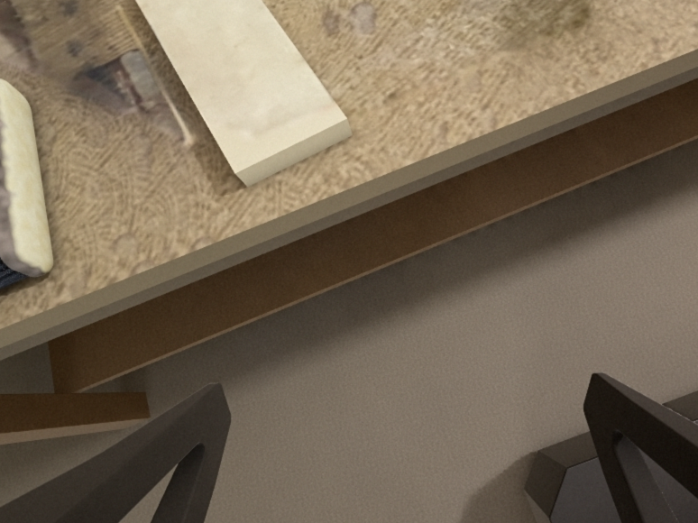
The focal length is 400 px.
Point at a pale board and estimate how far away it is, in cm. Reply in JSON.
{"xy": [234, 40], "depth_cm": 32.6}
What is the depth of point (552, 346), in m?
1.006
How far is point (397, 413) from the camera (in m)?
0.988
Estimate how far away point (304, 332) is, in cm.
106.2
